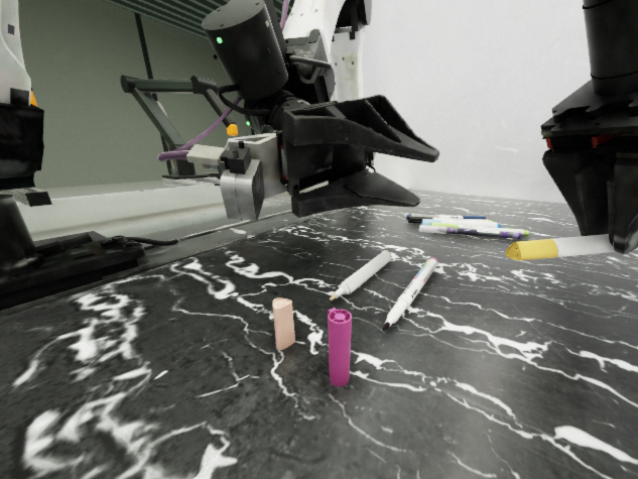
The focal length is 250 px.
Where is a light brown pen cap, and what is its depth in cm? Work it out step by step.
Location: (285, 311)
Opposite edges: (281, 298), (286, 347)
Size in the image = √((286 - 281)² + (347 - 298)²) = 49 px
Actual size ≈ 3.1 cm
Distance = focal length × actual size / size in the image = 250 × 3.1 / 49 = 15.8 cm
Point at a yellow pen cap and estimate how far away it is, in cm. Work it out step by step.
Location: (537, 247)
Opposite edges: (505, 252), (557, 247)
Size in the image = √((557 - 505)² + (252 - 247)²) = 52 px
Actual size ≈ 3.2 cm
Distance = focal length × actual size / size in the image = 250 × 3.2 / 52 = 15.4 cm
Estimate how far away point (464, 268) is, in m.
0.28
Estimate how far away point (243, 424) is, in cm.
11.5
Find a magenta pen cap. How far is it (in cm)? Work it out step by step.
Location: (341, 344)
Opposite edges: (339, 309), (339, 387)
Size in the image = 387 - 309 = 78 px
Actual size ≈ 4.2 cm
Distance = focal length × actual size / size in the image = 250 × 4.2 / 78 = 13.5 cm
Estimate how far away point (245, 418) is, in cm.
11.7
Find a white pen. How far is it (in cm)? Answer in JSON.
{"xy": [603, 242], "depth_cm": 17.6}
